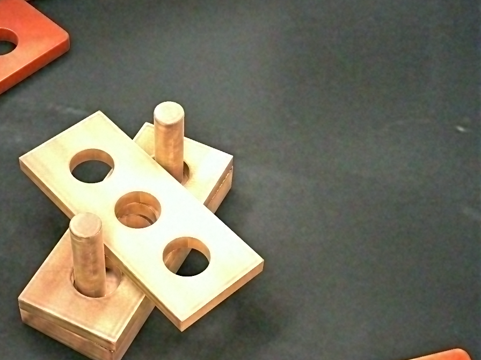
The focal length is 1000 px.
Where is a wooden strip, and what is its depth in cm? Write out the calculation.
Position in the image: (48, 299)
Opposite edges: (41, 265), (129, 329)
Size in pixels = sqrt((129 - 41)**2 + (329 - 265)**2) = 109 px
True size ~ 3.0 cm
Distance = focal length * true size / size in pixels = 1000 * 3.0 / 109 = 27.5 cm
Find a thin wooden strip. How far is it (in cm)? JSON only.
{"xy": [228, 275], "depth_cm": 25.6}
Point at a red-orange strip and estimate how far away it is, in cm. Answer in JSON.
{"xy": [39, 39], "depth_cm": 32.7}
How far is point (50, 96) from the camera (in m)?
0.32
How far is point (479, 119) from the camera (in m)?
0.32
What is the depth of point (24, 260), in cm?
28.1
